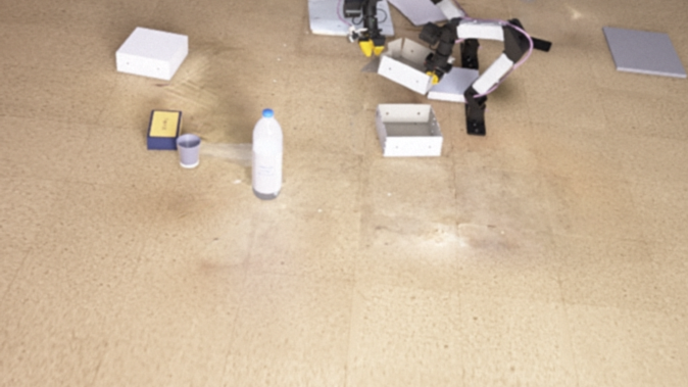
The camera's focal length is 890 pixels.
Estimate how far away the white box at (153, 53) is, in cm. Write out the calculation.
True size ~ 23.3 cm
Endpoints: (120, 47), (183, 59)
Size in pixels = sqrt((183 - 120)**2 + (59 - 47)**2) = 64 px
Depth = focal length * true size / size in pixels = 890 * 23.3 / 64 = 324.0 cm
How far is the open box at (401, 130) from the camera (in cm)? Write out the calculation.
True size ~ 22.1 cm
Endpoints: (376, 130), (439, 130)
Size in pixels = 439 - 376 = 63 px
Depth = focal length * true size / size in pixels = 890 * 22.1 / 63 = 312.2 cm
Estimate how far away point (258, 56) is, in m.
3.49
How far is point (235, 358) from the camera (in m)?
2.27
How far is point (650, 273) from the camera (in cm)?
272.2
